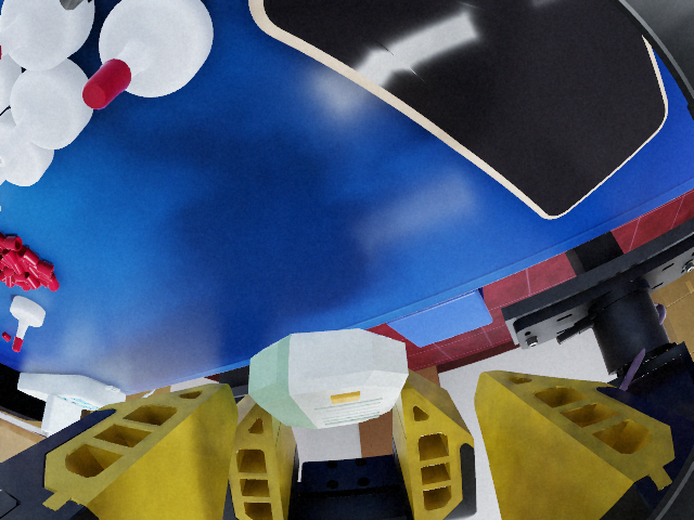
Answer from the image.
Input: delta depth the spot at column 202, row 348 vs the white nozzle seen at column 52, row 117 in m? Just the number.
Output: 0.181
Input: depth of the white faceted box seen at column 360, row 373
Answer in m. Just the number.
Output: 0.079
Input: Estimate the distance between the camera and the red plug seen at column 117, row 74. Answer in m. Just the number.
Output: 0.049
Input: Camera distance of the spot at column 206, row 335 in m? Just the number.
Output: 0.229
